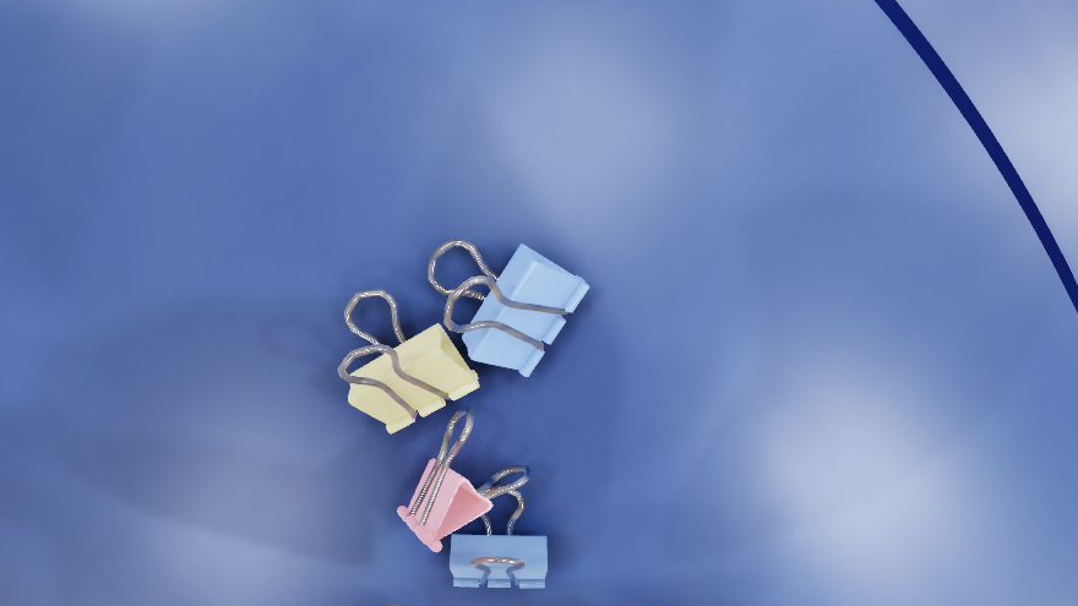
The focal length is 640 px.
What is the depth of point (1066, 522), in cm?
10.4
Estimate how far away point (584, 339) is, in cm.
8.6
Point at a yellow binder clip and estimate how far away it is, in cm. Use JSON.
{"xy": [375, 386], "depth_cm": 7.7}
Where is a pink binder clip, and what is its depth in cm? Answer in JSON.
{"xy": [435, 512], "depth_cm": 8.0}
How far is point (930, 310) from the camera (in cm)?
8.6
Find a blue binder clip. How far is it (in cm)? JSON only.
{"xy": [511, 560], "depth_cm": 8.3}
